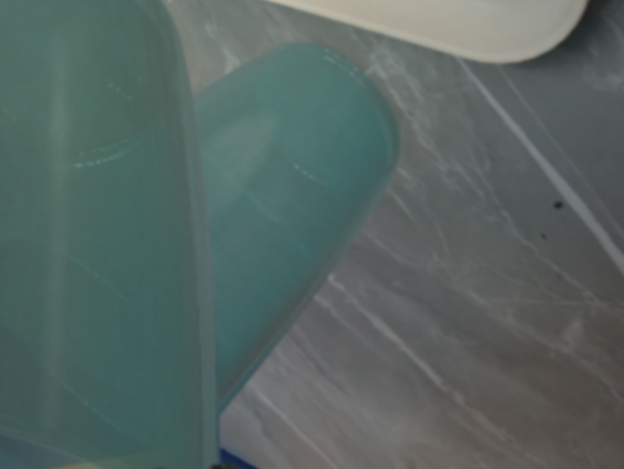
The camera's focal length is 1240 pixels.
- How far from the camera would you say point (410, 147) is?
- 15.3 inches
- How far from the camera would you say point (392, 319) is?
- 17.9 inches
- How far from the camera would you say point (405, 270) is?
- 17.0 inches
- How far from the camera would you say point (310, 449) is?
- 22.6 inches
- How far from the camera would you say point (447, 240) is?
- 16.0 inches
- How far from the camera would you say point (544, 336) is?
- 16.0 inches
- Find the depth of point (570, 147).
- 13.7 inches
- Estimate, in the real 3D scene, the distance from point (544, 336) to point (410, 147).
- 3.0 inches
